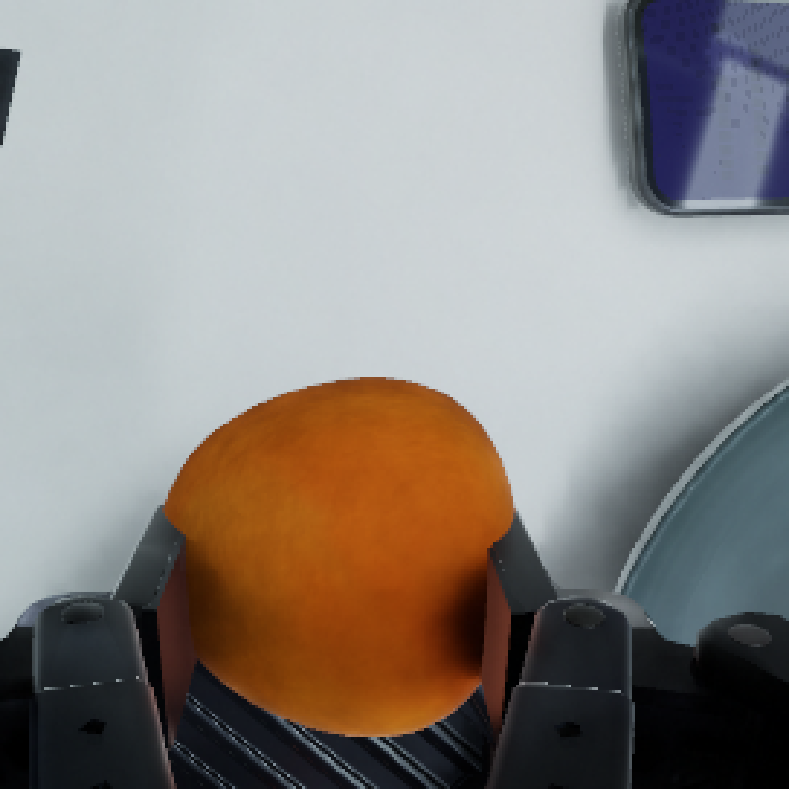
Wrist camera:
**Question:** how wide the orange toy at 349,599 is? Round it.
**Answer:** 5 centimetres

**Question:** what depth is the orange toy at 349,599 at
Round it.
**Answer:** 13 centimetres

